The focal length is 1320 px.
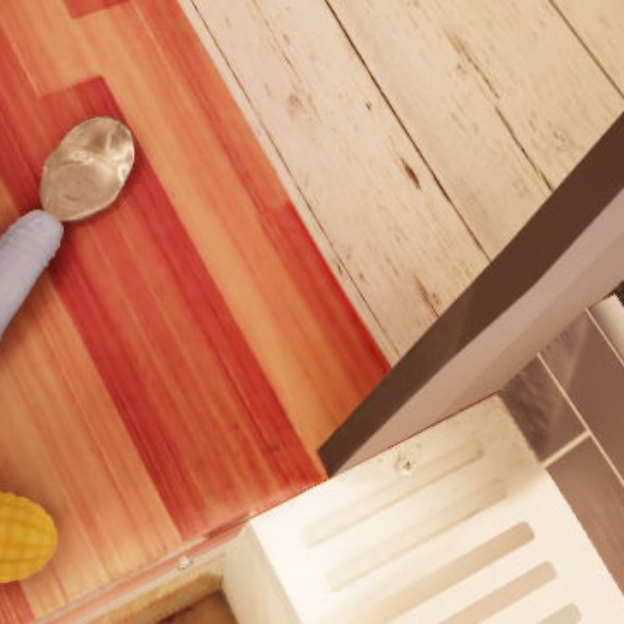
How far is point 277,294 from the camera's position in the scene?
0.544 m

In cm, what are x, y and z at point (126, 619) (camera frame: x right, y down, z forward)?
(-7.7, 12.7, 56.2)

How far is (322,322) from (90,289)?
0.095 m

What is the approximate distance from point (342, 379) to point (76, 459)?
4.34 inches

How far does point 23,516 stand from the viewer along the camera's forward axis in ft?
1.518

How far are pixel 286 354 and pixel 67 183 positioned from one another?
4.49 inches

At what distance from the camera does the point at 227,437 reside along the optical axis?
0.517 meters

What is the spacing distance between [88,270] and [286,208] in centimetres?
8.8

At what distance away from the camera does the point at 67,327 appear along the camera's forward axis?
0.520 m

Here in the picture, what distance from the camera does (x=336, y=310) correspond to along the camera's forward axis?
1.793ft

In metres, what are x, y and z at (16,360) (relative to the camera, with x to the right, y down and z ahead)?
(-0.114, 0.018, 0.511)

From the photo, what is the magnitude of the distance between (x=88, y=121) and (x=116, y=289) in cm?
7.3

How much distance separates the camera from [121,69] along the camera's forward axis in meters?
0.567

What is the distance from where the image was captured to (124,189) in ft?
1.793

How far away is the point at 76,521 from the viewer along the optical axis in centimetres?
49.4

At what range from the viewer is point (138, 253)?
0.537 meters

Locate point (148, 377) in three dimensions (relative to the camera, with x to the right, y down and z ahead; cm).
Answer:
(-6.4, 2.5, 52.0)
